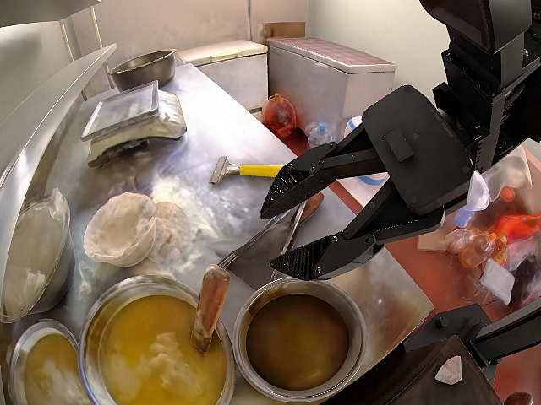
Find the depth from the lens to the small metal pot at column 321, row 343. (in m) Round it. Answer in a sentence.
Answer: The small metal pot at column 321, row 343 is at a depth of 0.26 m.
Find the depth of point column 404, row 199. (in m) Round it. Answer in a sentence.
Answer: Point column 404, row 199 is at a depth of 0.11 m.
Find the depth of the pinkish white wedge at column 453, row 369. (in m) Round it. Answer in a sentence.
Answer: The pinkish white wedge at column 453, row 369 is at a depth of 0.22 m.
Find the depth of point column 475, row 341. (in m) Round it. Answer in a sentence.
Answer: Point column 475, row 341 is at a depth of 0.59 m.
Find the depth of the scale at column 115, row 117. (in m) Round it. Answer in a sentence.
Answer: The scale at column 115, row 117 is at a depth of 0.57 m.
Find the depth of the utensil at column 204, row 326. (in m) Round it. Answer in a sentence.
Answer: The utensil at column 204, row 326 is at a depth of 0.24 m.
